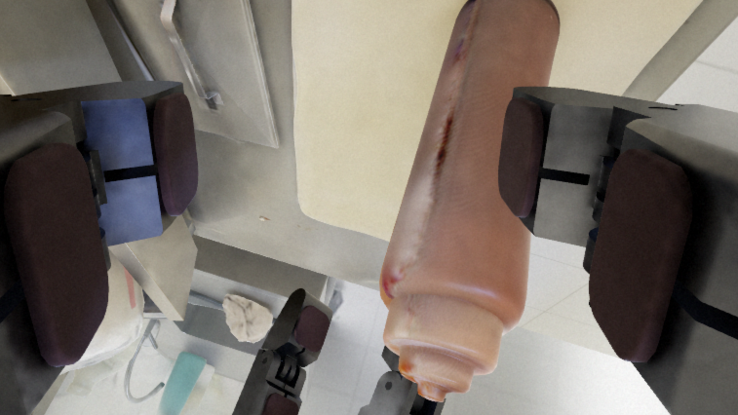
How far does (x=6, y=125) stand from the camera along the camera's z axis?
0.065 m

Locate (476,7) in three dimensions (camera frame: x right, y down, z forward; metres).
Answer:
(0.067, -0.124, 0.302)

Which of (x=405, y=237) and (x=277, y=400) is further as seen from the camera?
(x=277, y=400)

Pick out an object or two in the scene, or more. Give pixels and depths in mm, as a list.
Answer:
- crumpled rag (245, 313): 1090 mm
- reddish sauce squeeze bottle (482, 244): 207 mm

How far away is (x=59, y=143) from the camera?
68mm

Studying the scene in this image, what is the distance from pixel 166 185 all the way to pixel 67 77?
0.321m

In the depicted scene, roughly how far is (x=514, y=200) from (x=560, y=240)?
0.017m

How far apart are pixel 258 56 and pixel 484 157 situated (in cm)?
27.0

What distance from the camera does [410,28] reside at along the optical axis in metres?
0.355

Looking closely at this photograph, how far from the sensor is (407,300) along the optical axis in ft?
0.692

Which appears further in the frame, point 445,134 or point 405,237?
point 445,134

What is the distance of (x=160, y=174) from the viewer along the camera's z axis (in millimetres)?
115

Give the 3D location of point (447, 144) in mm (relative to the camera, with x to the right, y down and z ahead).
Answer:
(40, -31, 242)

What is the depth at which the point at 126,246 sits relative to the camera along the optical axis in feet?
1.659

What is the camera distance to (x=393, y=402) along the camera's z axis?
0.852 ft

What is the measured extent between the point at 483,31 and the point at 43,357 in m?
0.276

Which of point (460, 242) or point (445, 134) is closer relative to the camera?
point (460, 242)

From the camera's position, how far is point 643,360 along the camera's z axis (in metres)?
0.068
